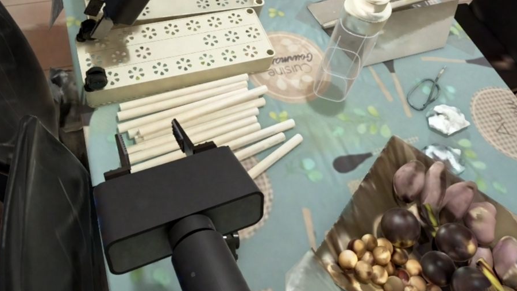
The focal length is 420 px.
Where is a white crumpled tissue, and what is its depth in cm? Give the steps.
Location: (447, 119)
Opposite edges: (440, 105), (453, 132)
Span in the image = √((453 − 440)² + (132 − 105)²) = 30 px
Actual span ≈ 6.2 cm
Distance = focal length × actual span ÷ span in the image = 420 × 6.2 ÷ 30 = 86.8 cm
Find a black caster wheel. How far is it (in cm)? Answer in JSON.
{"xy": [100, 80], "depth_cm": 67.6}
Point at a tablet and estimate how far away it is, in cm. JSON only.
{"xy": [404, 23], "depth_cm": 84.4}
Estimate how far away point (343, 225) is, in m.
0.645
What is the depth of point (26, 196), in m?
0.504
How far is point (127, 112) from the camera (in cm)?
72.7
